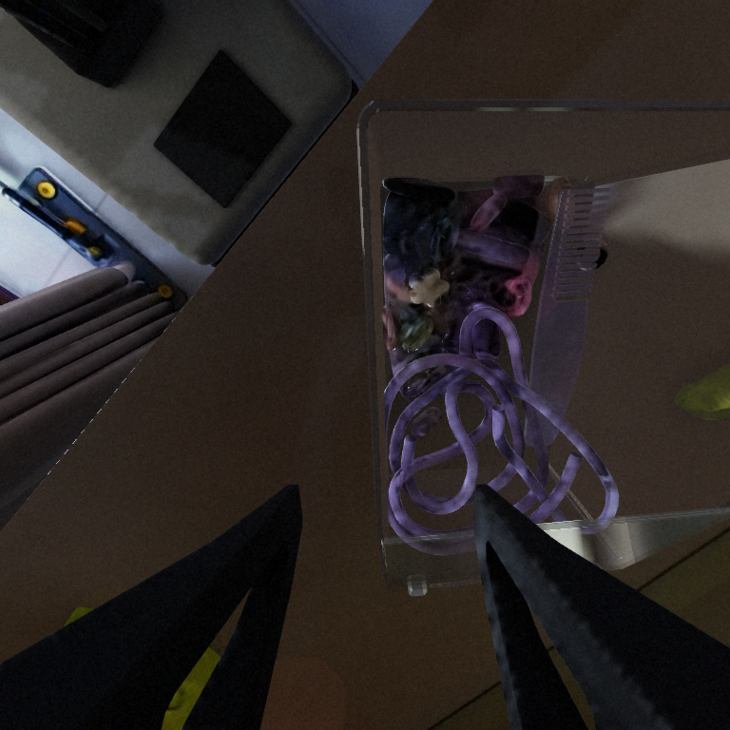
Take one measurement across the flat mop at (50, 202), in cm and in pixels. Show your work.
Actual span ≈ 9.8 cm
Endpoints: (37, 221), (64, 184)
Span in the image = √((64 - 37)² + (221 - 184)²) = 46 px
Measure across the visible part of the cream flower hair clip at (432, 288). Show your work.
Actual span ≈ 1.7 cm
Endpoints: (411, 288), (449, 288)
Span in the image = 449 - 411 = 38 px
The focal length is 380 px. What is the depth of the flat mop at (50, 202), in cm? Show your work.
Depth = focal length × actual span / span in the image = 380 × 9.8 / 46 = 81.0 cm
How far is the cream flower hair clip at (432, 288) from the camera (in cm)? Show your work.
Depth = focal length × actual span / span in the image = 380 × 1.7 / 38 = 17.0 cm
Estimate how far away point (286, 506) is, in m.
0.094
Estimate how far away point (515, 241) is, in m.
0.186
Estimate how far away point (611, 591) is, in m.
0.057
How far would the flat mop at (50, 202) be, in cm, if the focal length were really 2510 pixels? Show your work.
Depth = focal length × actual span / span in the image = 2510 × 9.8 / 46 = 534.7 cm
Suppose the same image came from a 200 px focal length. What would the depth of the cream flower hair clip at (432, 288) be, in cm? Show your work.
Depth = focal length × actual span / span in the image = 200 × 1.7 / 38 = 8.9 cm
